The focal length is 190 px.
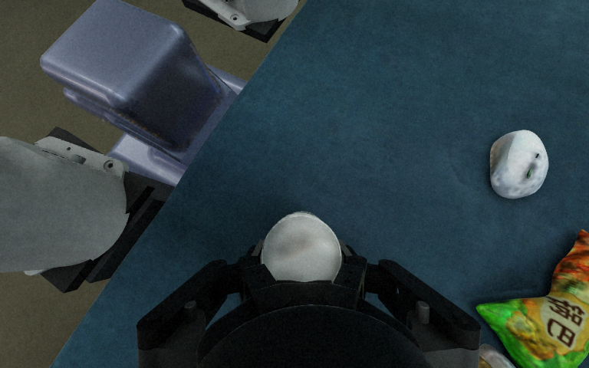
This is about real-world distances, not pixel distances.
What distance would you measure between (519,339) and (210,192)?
1.393 feet

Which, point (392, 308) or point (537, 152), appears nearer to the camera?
point (392, 308)

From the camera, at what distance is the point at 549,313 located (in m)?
0.213

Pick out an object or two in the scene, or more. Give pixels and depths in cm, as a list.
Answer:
- white computer mouse [516, 150]: 26.2 cm

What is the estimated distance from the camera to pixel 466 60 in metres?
0.337

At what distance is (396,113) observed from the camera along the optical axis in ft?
1.035

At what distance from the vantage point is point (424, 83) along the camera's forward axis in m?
0.328

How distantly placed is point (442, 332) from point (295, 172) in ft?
0.787

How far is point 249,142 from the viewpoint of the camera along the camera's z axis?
0.311 metres

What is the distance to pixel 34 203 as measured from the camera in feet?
0.620

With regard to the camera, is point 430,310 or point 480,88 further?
point 480,88

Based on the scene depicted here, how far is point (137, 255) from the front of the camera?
0.893ft

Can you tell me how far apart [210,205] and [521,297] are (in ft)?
1.456

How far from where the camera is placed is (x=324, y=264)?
0.417 feet

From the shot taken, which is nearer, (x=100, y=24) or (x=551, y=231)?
(x=551, y=231)

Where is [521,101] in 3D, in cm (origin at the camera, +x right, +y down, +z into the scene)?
(38.1, -13.8, 31.5)

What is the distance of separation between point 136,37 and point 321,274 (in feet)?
1.591

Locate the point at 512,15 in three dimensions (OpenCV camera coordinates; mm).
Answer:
(417, -322, 359)
